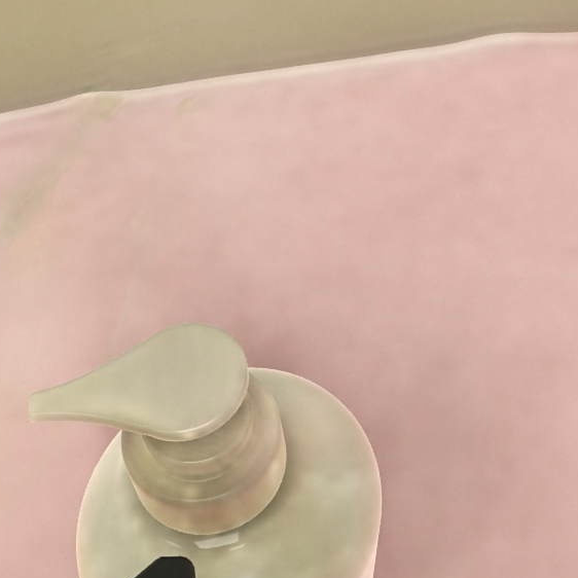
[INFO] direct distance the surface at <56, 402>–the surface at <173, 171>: 0.276m
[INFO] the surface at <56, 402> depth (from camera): 0.163m
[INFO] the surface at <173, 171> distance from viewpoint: 0.427m
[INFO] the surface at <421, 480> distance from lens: 0.328m
